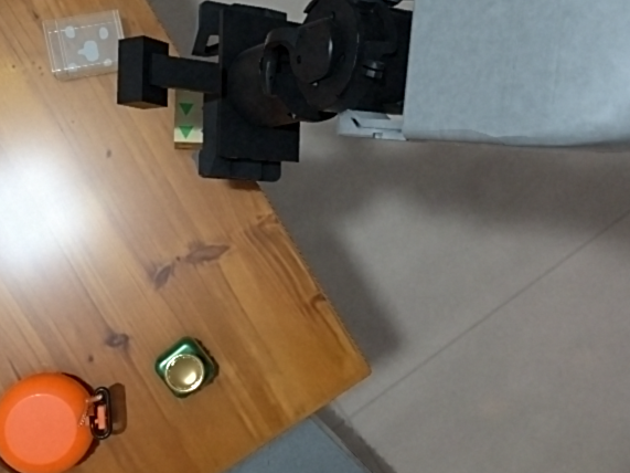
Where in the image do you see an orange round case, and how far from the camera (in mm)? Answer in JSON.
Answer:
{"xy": [51, 411], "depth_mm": 603}

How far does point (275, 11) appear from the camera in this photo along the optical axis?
56.9cm

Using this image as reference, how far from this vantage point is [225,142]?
1.730ft

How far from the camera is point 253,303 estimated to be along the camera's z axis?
0.670 metres

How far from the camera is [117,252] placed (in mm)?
650

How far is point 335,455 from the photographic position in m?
1.116

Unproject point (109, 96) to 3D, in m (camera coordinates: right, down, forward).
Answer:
(-0.176, -0.120, 0.648)

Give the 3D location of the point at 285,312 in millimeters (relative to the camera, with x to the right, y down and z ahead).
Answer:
(-27, 65, 675)

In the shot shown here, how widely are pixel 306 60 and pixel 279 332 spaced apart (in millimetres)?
307

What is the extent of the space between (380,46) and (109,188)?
325mm

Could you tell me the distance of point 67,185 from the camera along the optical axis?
2.108ft

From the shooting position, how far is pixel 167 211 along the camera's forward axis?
657 millimetres

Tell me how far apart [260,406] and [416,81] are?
1.224 ft

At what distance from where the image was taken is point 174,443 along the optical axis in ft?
2.160
